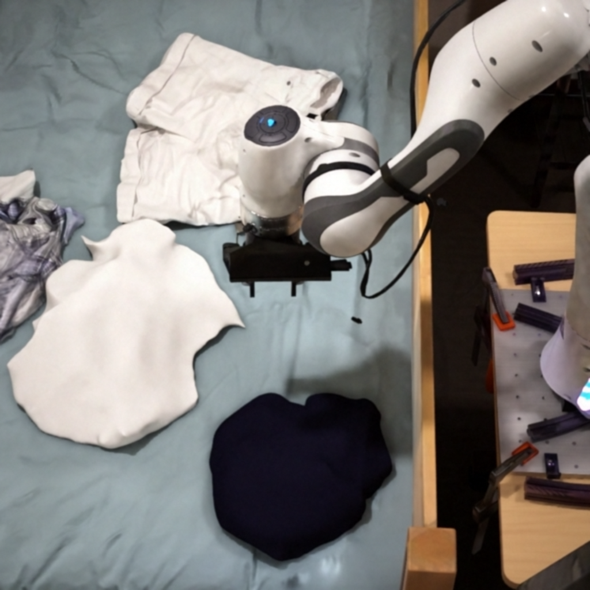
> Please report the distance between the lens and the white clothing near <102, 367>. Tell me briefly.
Approximately 1.94 metres.
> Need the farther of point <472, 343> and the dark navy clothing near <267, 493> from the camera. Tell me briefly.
Looks like point <472, 343>.
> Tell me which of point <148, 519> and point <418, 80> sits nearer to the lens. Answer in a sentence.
Point <148, 519> sits closer.
